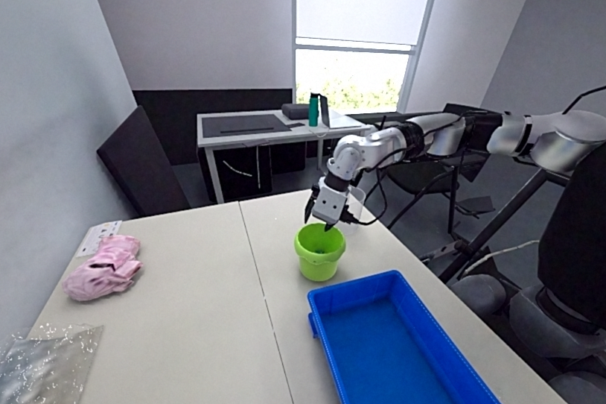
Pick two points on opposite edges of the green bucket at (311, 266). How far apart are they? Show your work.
True span ≈ 13.5 cm
Edge pixels: (320, 222), (320, 280)
Apparent span = 280 − 222 = 58 px
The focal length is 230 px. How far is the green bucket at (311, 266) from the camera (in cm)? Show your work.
Distance from the camera = focal length × true span / apparent span = 230 × 13.5 / 58 = 53.5 cm
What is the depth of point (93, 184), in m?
0.726
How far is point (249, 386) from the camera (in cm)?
35.8
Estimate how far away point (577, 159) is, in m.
0.345
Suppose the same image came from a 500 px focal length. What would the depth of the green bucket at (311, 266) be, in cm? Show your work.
Distance from the camera = focal length × true span / apparent span = 500 × 13.5 / 58 = 116.4 cm
